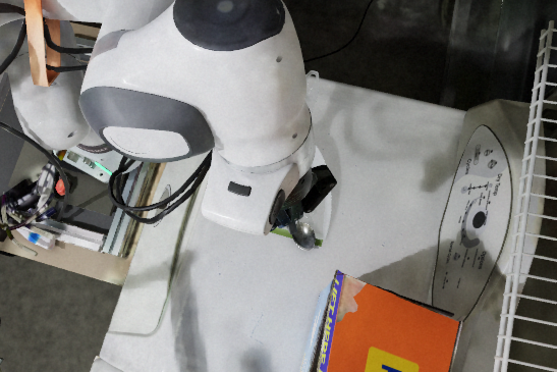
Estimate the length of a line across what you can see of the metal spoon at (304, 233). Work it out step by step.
Physical span ≈ 4.9 cm
Opposite edges: (300, 248), (308, 224)
Apparent span = √((308 - 300)² + (248 - 224)²) = 25 px
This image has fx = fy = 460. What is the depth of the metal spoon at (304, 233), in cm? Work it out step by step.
Depth = focal length × physical span / apparent span = 460 × 4.9 / 25 = 90.2 cm
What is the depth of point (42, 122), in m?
0.66
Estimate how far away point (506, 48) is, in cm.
179.4
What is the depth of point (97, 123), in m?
0.35
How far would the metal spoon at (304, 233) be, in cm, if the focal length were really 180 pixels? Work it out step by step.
Depth = focal length × physical span / apparent span = 180 × 4.9 / 25 = 35.3 cm
